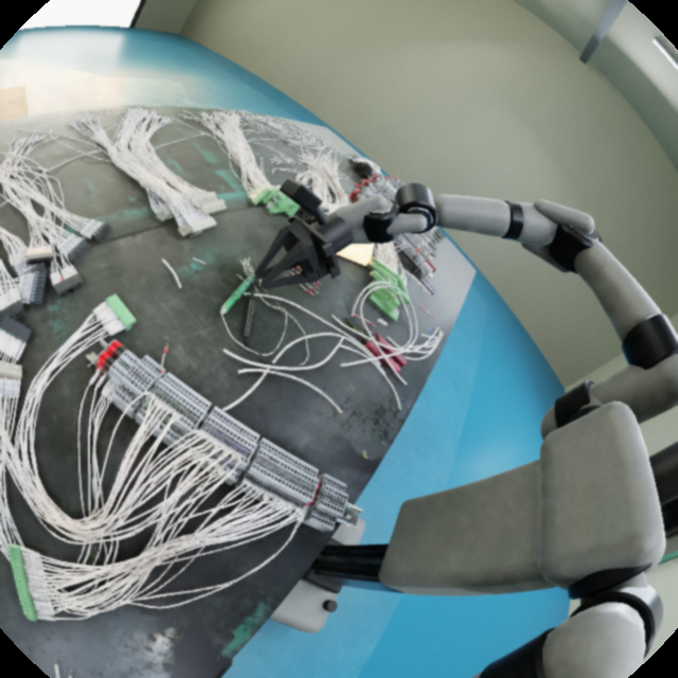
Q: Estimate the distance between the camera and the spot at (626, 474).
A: 7.0 inches.
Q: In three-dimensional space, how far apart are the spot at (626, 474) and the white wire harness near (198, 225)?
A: 27.6 inches.
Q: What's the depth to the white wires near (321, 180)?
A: 38.3 inches.
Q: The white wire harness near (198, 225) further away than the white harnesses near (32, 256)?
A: Yes.
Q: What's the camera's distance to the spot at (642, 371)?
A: 9.7 inches.
